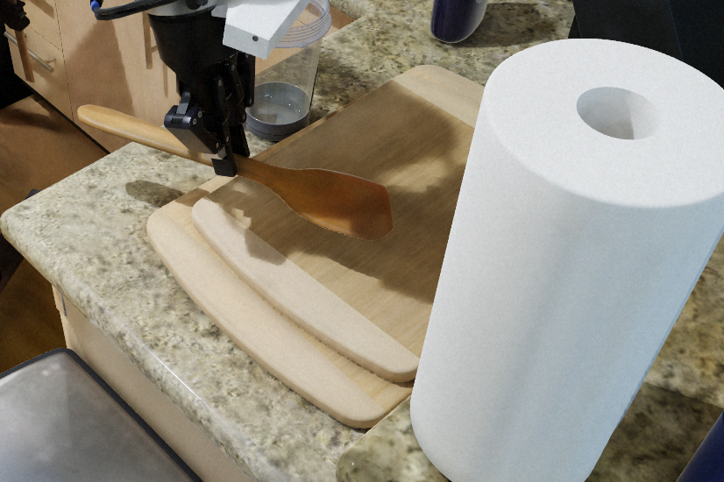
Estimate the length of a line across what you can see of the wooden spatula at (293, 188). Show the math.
True size ≈ 15.0 cm
Edges: (237, 172), (391, 216)
Size in the image = sqrt((391 - 237)^2 + (216 - 172)^2) = 160 px
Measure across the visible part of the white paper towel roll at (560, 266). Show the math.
True size ≈ 12.9 cm
Edges: (448, 240), (688, 297)
Size in the image = sqrt((688 - 448)^2 + (297 - 240)^2) = 247 px
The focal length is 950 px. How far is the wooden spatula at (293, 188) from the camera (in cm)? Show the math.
Depth = focal length * true size / size in the image = 950 * 15.0 / 160 = 89.1 cm
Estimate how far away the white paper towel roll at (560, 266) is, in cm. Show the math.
Depth = focal length * true size / size in the image = 950 * 12.9 / 247 = 49.6 cm
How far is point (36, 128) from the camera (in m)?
2.36
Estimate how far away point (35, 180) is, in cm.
223.2
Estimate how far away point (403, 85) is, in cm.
107.9
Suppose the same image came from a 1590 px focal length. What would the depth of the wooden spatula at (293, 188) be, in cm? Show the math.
Depth = focal length * true size / size in the image = 1590 * 15.0 / 160 = 149.1 cm
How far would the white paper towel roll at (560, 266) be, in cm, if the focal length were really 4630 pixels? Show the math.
Depth = focal length * true size / size in the image = 4630 * 12.9 / 247 = 241.8 cm
